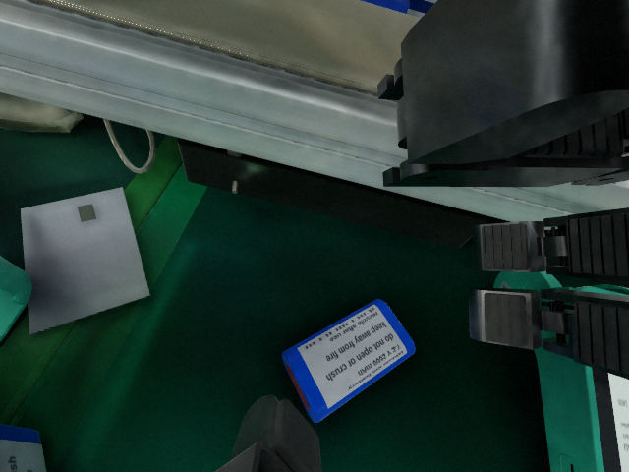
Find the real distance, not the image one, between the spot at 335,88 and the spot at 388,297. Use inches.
~5.3 in.
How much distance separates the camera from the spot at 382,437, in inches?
~5.7 in.
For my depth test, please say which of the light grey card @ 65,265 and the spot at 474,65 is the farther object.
The light grey card @ 65,265.
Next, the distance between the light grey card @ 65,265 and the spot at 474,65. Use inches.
~8.2 in.
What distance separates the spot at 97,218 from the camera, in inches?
~7.1 in.
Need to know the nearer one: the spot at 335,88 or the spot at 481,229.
The spot at 481,229.
